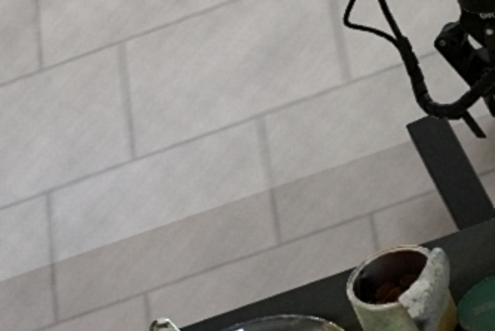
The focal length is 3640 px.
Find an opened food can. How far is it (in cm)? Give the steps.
Pixel: (424, 312)
Endpoints: (354, 309), (450, 295)
Apparent span = √((450 - 354)² + (309 - 295)²) = 97 px
Actual span ≈ 8.4 cm
Distance from the camera = focal length × actual span / apparent span = 3640 × 8.4 / 97 = 315.2 cm
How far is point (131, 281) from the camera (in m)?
4.698
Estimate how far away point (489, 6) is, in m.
2.926
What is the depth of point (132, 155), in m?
4.914
